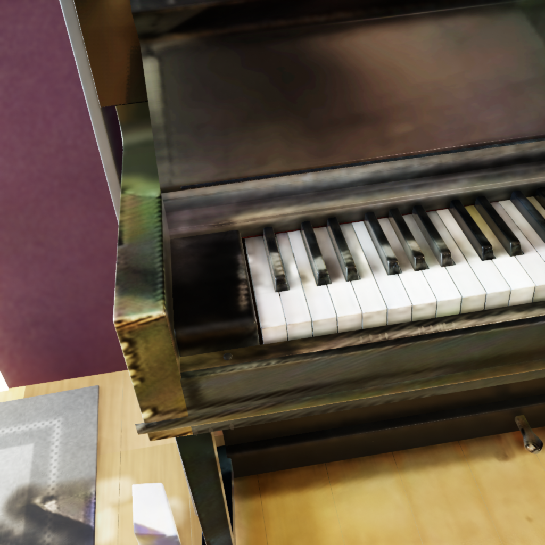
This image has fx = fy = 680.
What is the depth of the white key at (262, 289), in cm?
64.8
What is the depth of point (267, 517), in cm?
129.6
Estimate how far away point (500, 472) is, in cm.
133.3
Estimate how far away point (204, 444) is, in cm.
88.3
